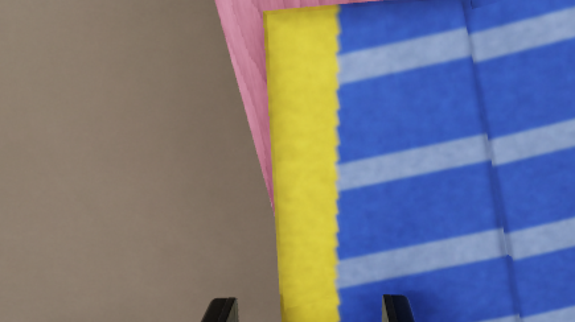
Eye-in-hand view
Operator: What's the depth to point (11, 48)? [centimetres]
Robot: 24.7 cm
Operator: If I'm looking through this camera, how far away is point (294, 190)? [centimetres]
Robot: 13.2 cm
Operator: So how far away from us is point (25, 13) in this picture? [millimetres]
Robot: 243 mm
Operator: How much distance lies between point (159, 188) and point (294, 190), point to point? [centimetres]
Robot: 13.9 cm
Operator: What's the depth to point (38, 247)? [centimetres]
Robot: 26.8 cm
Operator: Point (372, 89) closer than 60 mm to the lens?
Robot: No
